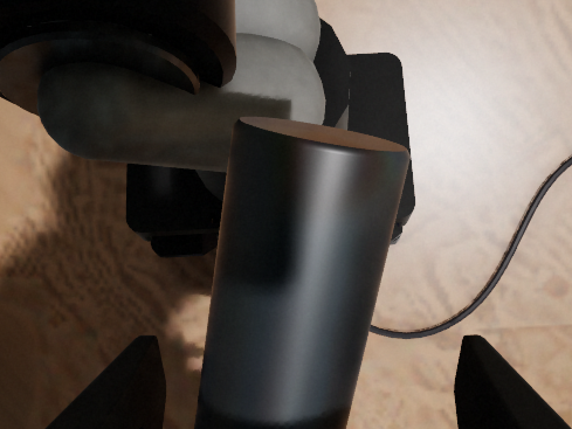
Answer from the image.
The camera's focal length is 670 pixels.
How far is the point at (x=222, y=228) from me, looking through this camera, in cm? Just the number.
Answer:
9
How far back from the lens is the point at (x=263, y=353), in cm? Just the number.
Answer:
9
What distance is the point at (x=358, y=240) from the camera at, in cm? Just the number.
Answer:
8
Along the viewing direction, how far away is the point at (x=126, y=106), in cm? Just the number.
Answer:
13
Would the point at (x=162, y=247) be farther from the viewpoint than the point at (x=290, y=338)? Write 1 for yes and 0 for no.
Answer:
1
